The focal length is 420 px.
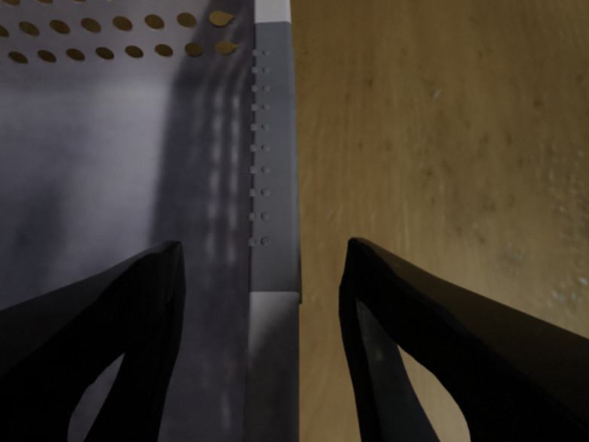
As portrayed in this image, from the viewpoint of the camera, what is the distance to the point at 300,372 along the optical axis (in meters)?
0.171

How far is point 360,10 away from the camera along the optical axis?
251 millimetres

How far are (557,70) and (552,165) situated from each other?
0.060 metres

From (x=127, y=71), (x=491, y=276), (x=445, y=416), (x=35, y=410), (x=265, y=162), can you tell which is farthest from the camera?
(x=127, y=71)

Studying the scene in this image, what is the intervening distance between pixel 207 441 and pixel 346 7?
0.777ft

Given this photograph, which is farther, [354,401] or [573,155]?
[573,155]

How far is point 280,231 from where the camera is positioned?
0.315 ft

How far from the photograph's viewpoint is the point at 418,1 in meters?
0.254

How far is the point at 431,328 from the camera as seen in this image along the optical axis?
55 mm

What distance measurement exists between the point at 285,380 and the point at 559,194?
7.08 inches

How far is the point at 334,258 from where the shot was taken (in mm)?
190

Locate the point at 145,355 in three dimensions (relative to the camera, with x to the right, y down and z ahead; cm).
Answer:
(-3.1, 2.8, 8.5)

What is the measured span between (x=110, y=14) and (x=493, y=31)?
203 millimetres

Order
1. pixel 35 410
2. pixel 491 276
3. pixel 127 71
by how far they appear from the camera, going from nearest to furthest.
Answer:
pixel 35 410, pixel 491 276, pixel 127 71

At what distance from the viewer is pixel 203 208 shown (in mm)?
189

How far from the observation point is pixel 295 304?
0.089 metres

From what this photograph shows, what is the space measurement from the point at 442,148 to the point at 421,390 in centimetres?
11.4

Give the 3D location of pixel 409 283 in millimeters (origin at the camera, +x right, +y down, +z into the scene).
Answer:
(18, 10, 67)

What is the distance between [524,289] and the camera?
0.615 feet

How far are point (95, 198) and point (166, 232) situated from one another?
41 millimetres

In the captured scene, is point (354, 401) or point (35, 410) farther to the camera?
point (354, 401)

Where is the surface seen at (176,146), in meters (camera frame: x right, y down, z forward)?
(-0.058, -0.036, 0.203)

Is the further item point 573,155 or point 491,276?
point 573,155
